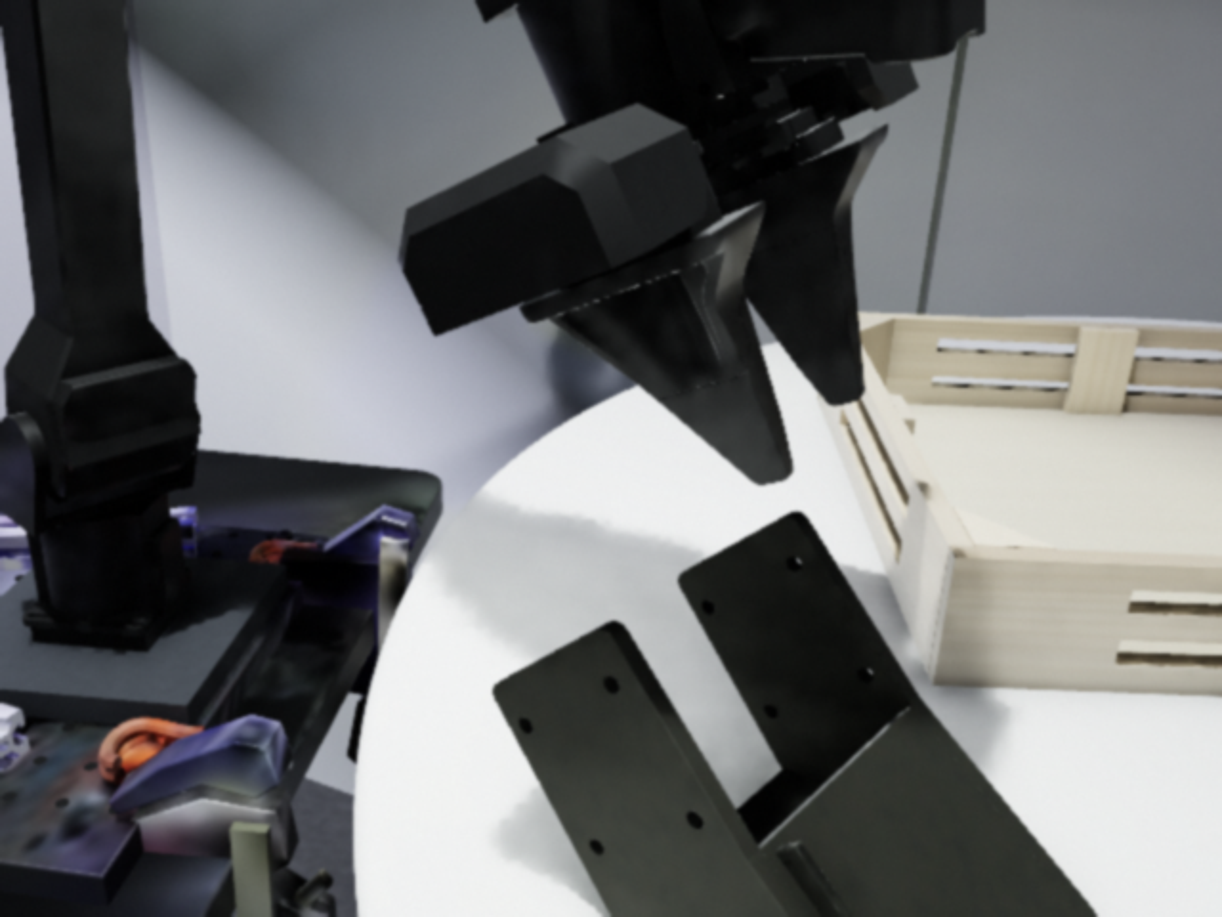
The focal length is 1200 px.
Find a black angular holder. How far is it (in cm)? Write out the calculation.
Position in the image: (867, 795)
Endpoints: (609, 911), (935, 716)
Span in pixels = √((935 - 609)² + (911 - 716)²) = 380 px
Physical span ≈ 10.4 cm
Depth = focal length × physical span / span in pixels = 1200 × 10.4 / 380 = 32.8 cm
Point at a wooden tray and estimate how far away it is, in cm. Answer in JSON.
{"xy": [976, 568], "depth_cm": 40.4}
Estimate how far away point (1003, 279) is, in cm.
123.7
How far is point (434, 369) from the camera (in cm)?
158.2
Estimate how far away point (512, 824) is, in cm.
35.0
